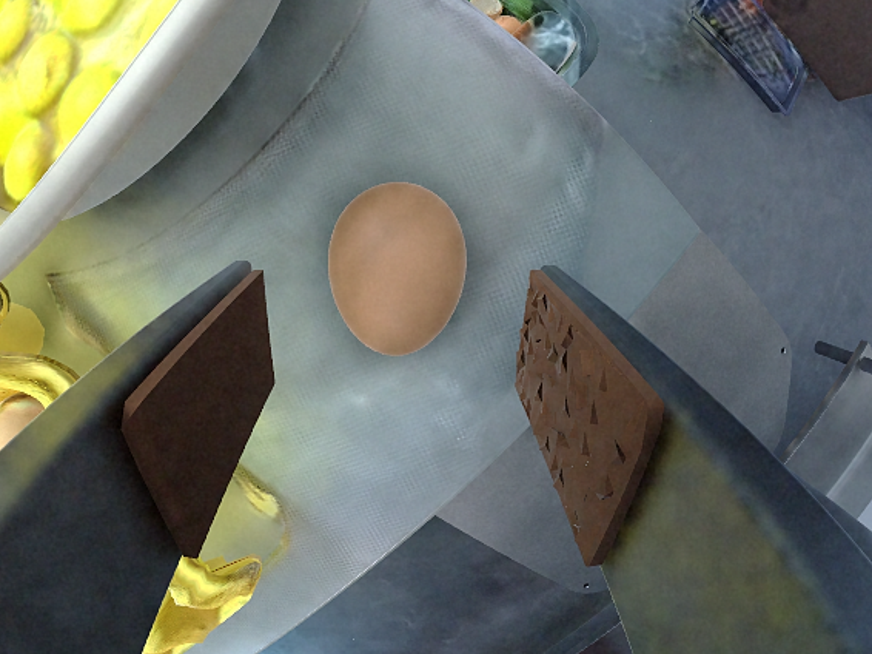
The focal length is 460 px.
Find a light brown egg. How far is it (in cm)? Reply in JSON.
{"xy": [399, 249], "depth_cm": 11.6}
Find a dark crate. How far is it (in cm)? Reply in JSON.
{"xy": [735, 60], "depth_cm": 77.0}
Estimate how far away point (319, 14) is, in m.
0.14
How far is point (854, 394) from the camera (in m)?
0.78
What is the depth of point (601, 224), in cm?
15.3
